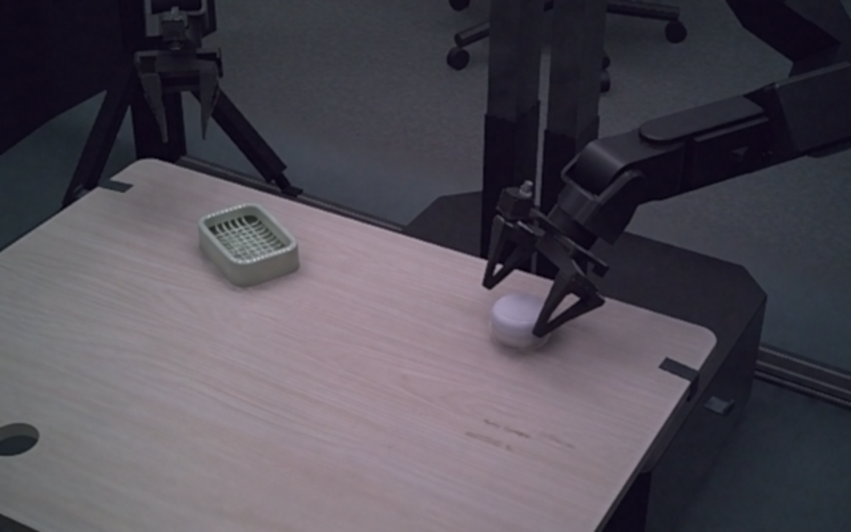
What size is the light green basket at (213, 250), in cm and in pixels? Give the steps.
Actual size ≈ 10.1 cm
Edge pixels: (207, 258), (288, 230)
Size in the image = √((288 − 207)² + (258 − 230)²) = 86 px
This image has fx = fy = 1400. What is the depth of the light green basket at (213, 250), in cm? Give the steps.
Depth = focal length × actual size ÷ size in the image = 1400 × 10.1 ÷ 86 = 164.4 cm
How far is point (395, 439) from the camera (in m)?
1.375
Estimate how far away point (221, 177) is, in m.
2.994
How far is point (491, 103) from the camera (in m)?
1.981
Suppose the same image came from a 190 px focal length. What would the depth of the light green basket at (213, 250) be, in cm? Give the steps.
Depth = focal length × actual size ÷ size in the image = 190 × 10.1 ÷ 86 = 22.3 cm
